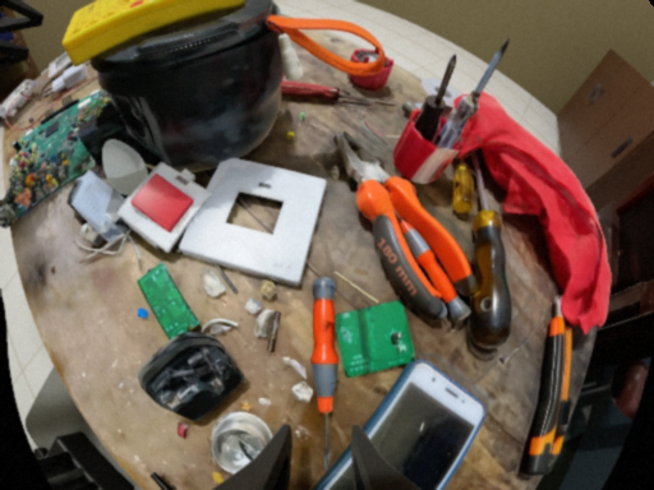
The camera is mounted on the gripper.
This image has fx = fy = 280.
Need to know how much deeper the red cloth @ x=575, y=269 is than the black hollow housing @ x=187, y=370. I need it in centimetres. Answer: 6.3cm.
Find which of the surface at x=188, y=336 and the orange handled screwdriver @ x=323, y=296 lies farther from the camera. Answer: The orange handled screwdriver @ x=323, y=296 is farther.
Does the clear handled screwdriver @ x=468, y=103 appear deeper in the image than the surface at x=365, y=114? (yes/no) Answer: no
Tell me which of the white switch cover plate @ x=222, y=243 and the surface at x=176, y=118 is more distant from the lens. Answer: My answer is the white switch cover plate @ x=222, y=243.
So how far away from us is the surface at x=401, y=225 in this picture (centimetres)? Answer: Estimated at 20.9cm.
Say the depth of the surface at x=180, y=356. I need it in centimetres. Answer: 12.7cm.
Estimate the distance that separates the clear handled screwdriver @ x=468, y=103 and the surface at x=176, y=118. I need it in centimetres. Answer: About 20.2cm.
